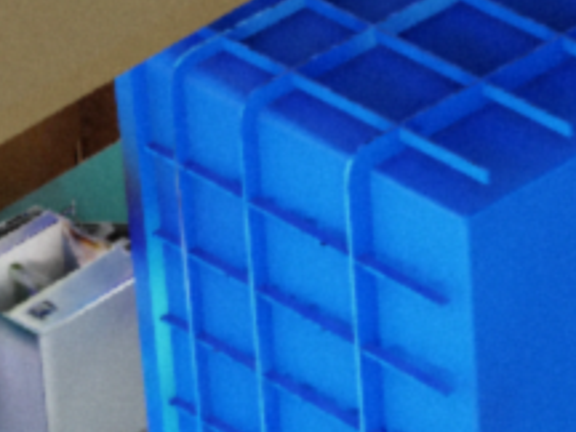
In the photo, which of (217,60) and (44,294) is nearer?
(217,60)

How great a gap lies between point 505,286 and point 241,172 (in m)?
0.215

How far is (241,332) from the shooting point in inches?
149.27

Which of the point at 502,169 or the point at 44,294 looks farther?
the point at 44,294

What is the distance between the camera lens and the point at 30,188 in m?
5.012

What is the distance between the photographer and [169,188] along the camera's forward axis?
377.6cm

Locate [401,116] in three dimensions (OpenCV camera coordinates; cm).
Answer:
(7.9, -7.0, 364.7)

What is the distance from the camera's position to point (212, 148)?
3.718m

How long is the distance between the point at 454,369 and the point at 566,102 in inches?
8.06

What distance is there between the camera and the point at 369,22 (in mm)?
3720

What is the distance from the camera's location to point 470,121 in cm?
363.9

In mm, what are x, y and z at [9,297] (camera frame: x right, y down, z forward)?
(-220, 64, 4101)

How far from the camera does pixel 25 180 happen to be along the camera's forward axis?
4.998 m

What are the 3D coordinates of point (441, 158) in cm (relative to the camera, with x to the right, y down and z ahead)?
(10.5, -3.9, 357.8)

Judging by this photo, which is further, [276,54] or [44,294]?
[44,294]

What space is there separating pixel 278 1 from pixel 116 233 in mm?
618

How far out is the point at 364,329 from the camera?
3655 mm

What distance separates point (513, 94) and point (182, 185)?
0.270 meters

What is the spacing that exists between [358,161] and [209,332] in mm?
288

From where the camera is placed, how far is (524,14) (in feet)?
12.301

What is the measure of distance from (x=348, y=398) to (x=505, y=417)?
0.441 feet
